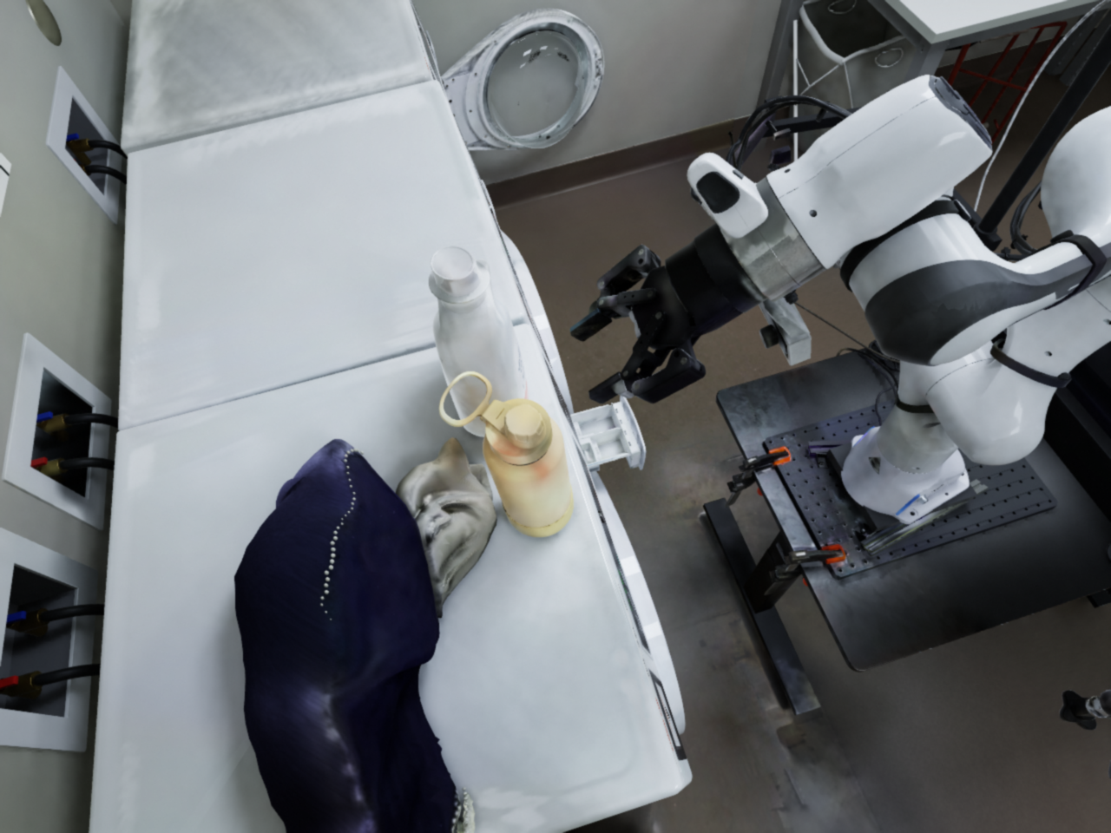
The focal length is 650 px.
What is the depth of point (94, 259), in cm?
133.1
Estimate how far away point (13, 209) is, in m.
1.120
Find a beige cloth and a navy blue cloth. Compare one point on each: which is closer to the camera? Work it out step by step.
Beige cloth: at (448, 528), depth ≈ 85.3 cm
Navy blue cloth: at (344, 597), depth ≈ 70.5 cm
Compare the depths: 70.5 < 85.3
Answer: navy blue cloth
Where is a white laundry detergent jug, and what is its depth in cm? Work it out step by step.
Position in the image: (487, 327)
Edges: (433, 337), (510, 318)
Size in pixels = √((510 − 433)² + (337 − 318)²) = 79 px
True size ≈ 9.7 cm
Distance from the camera = focal length × true size ÷ size in pixels = 650 × 9.7 ÷ 79 = 79.8 cm
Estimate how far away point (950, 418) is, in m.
0.907
